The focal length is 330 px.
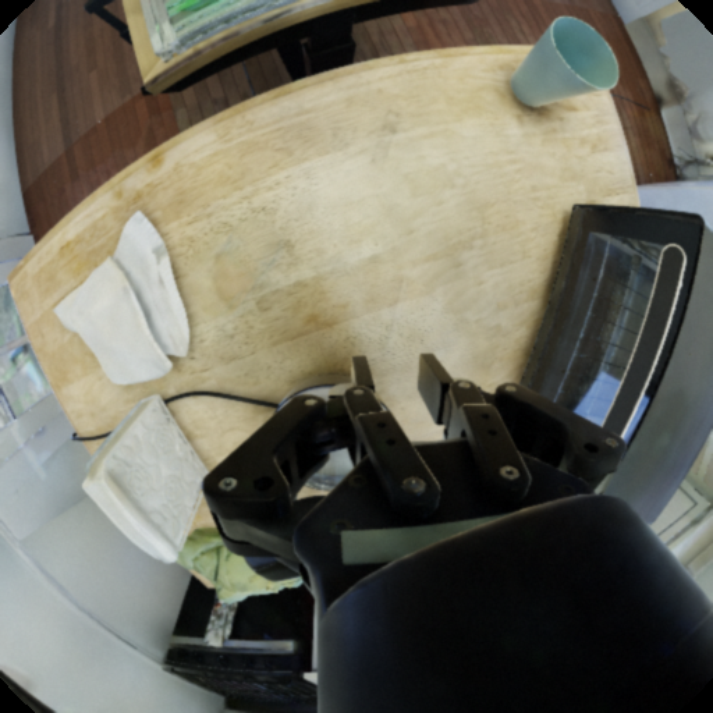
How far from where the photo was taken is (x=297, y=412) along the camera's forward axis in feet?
0.364

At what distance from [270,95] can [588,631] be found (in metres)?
0.444

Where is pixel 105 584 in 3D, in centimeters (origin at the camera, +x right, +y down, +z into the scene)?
(-120.0, 108.7, 98.3)

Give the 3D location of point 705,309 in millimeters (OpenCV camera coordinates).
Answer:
(323, -43, 181)

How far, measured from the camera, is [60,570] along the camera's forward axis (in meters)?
0.791

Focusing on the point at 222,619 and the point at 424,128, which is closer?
the point at 424,128

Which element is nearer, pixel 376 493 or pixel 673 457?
pixel 376 493

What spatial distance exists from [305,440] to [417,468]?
0.054 metres

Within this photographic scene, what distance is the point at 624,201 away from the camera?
1.101 ft

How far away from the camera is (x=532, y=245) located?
1.188ft

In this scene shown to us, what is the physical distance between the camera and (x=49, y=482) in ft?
3.100

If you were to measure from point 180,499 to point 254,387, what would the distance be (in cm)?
18.6

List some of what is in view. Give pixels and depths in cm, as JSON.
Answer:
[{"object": "white cloth napkin", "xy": [114, 300], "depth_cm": 33.7}, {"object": "white napkin holder", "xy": [156, 515], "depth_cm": 31.3}, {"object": "teal plastic cup", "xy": [564, 73], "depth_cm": 18.7}]

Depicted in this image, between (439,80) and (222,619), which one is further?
(222,619)

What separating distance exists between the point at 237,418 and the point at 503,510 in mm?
416

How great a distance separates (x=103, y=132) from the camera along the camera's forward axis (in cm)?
94.5

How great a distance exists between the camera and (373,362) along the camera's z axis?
1.344 ft

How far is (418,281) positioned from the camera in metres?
0.376
